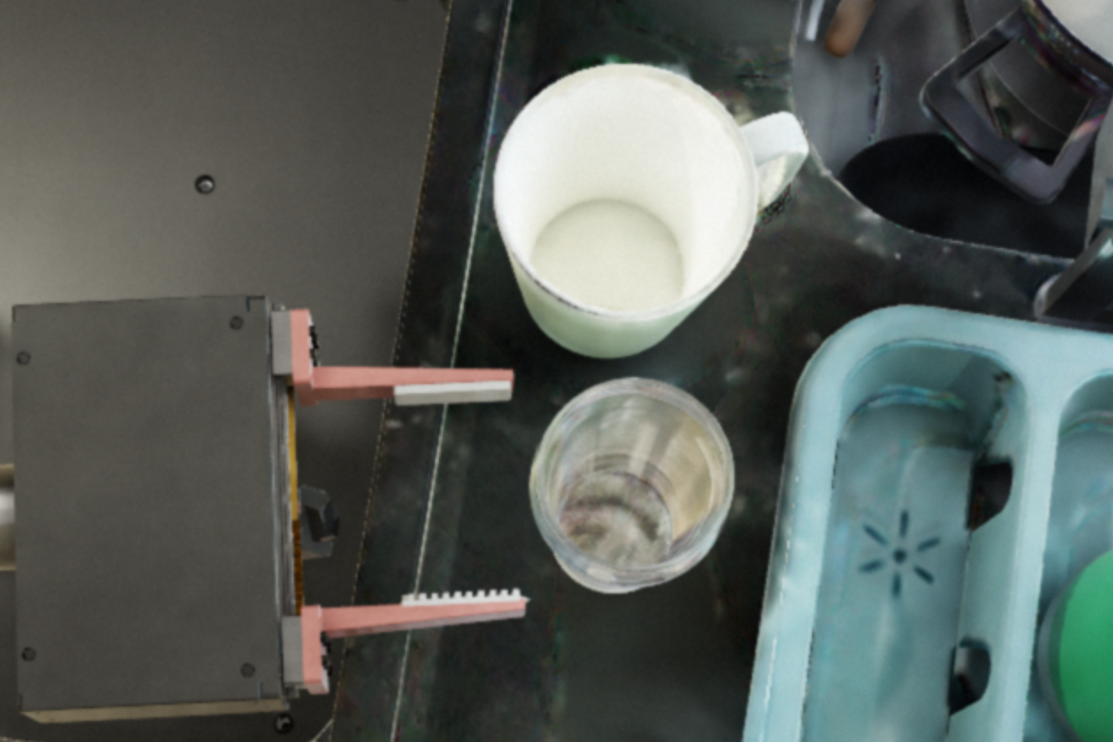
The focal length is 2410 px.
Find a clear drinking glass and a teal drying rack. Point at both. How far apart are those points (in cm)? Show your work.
Clear drinking glass: at (591, 502), depth ≈ 93.4 cm
Teal drying rack: at (919, 385), depth ≈ 92.6 cm
Gap across the image ≈ 13.3 cm
Depth gap = 93.4 − 92.6 = 0.8 cm
Straight-line distance = √(gap across the image² + depth gap²) = √(13.3² + 0.8²) = 13.3 cm
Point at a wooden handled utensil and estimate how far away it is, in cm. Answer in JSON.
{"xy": [837, 38], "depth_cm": 111.1}
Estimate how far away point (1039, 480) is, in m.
0.884
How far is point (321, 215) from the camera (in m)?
1.554
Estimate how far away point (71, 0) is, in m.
1.571
